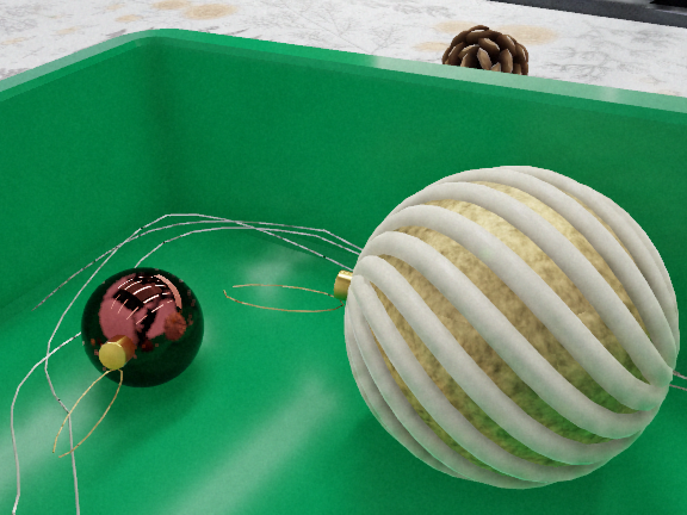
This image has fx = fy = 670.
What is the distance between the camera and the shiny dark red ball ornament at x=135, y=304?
about 0.15 metres
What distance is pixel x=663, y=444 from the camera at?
about 0.15 metres
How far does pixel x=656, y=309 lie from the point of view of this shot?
about 0.11 metres
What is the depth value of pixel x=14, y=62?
about 0.40 metres
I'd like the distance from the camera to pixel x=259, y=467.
about 0.15 metres
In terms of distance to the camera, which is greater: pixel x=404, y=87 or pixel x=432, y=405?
pixel x=404, y=87
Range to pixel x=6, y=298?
about 0.20 metres
